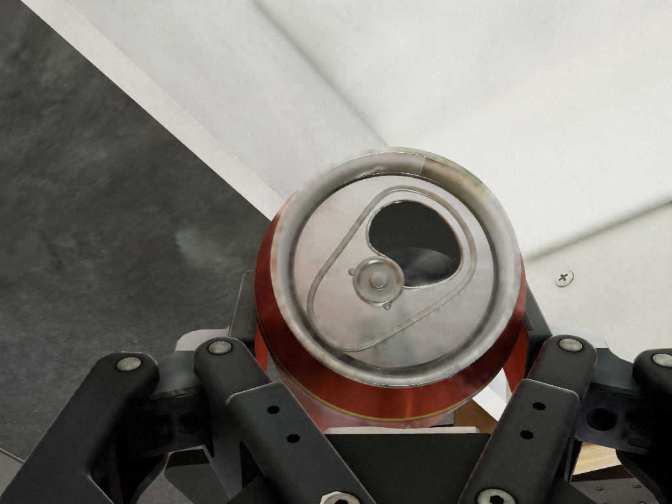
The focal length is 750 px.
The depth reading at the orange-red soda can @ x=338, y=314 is 16.4 centimeters.
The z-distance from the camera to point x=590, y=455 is 35.7 centimeters.
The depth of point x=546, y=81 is 35.6 centimeters.
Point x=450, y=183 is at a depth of 17.4 centimeters.
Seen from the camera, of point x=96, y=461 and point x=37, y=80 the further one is point x=37, y=80.
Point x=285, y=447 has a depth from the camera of 13.0 centimeters.
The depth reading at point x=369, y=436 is 14.2 centimeters.
